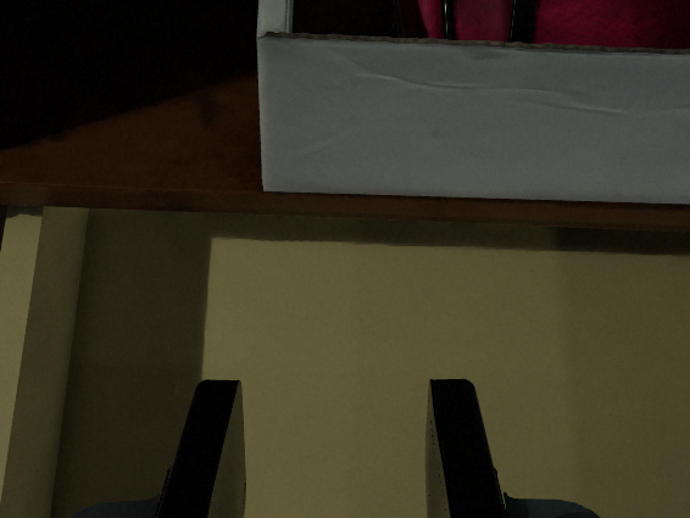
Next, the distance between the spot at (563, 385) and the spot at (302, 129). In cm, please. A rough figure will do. 19cm.
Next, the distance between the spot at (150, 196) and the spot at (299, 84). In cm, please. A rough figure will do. 8cm.
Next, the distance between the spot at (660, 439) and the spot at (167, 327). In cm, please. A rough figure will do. 20cm.
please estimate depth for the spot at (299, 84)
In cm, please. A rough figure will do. 22cm.
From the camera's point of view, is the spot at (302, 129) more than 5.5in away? Yes.
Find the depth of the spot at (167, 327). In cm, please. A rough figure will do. 38cm.
